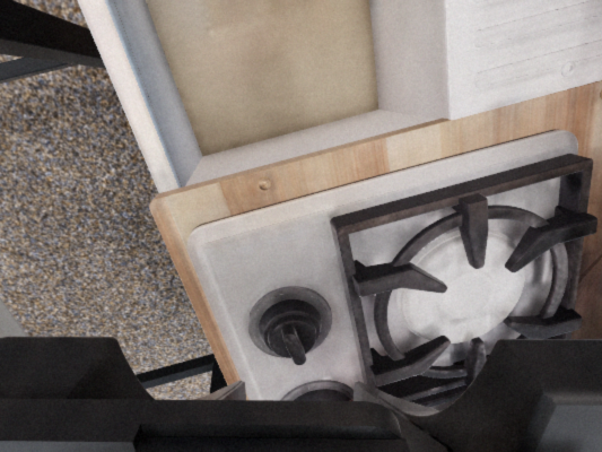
does the stove knob at [296, 335] sit closer to the lens than point [197, 57] does
a: No b: Yes
b
Find the depth of point [307, 0].
a: 127 mm b: 228 mm c: 409 mm d: 71 mm
b
In this picture, how far from the camera is point [83, 188]?
a: 1328 mm b: 660 mm
b
Based on this photo, what's the distance between point [83, 188] and the stove knob at [296, 335]?
a: 665 mm b: 5543 mm c: 1349 mm d: 2734 mm
a
How far is point [221, 33] located from point [240, 396]?
a: 222 mm b: 451 mm
a
Depth estimate for point [334, 34], please.
a: 484 mm b: 240 mm
b
camera to point [301, 74] distance pls
a: 248 mm b: 27 mm c: 119 mm d: 57 mm
a
Can you tell if point [221, 33] is more than 100 mm away from the camera?
a: No b: Yes
b
